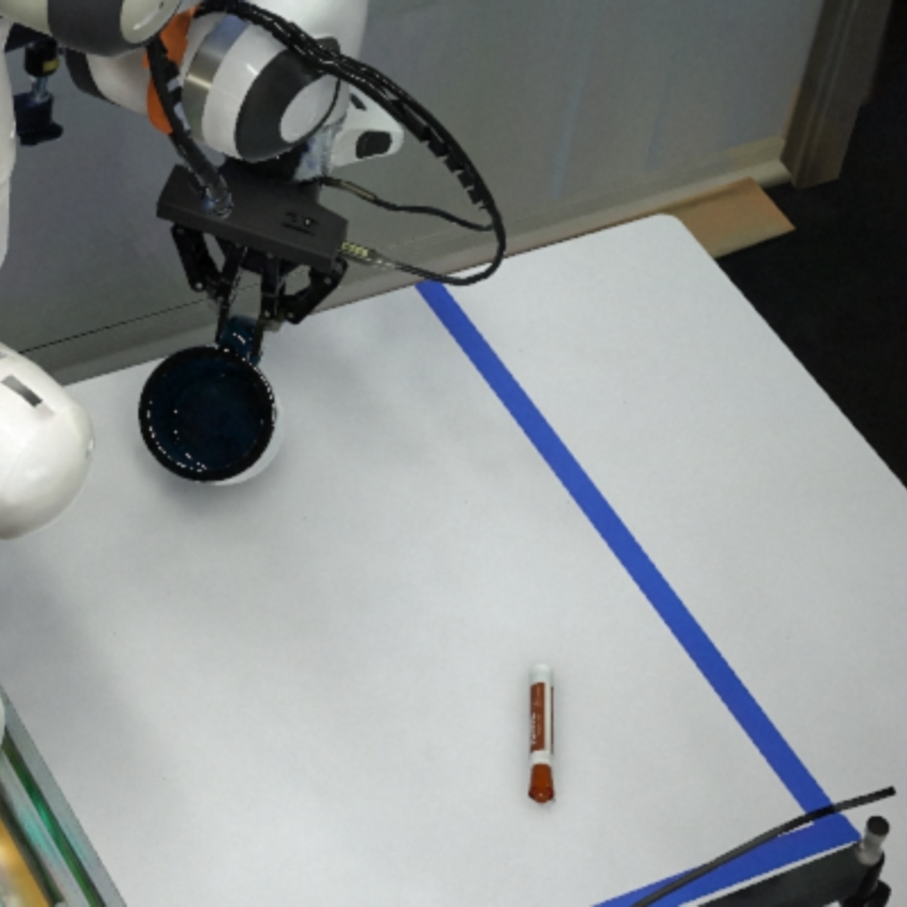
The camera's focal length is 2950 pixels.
Input: Please compute the straight-line distance between the brown marker at [536, 738] and the dark blue mug at [209, 434]. [metres] Roughly is fine.
Output: Straight line: 0.4 meters.
Input: Let's figure out how wide the dark blue mug at [209, 434] is. [metres] Roughly is fine.
Output: Maybe 0.1 meters.
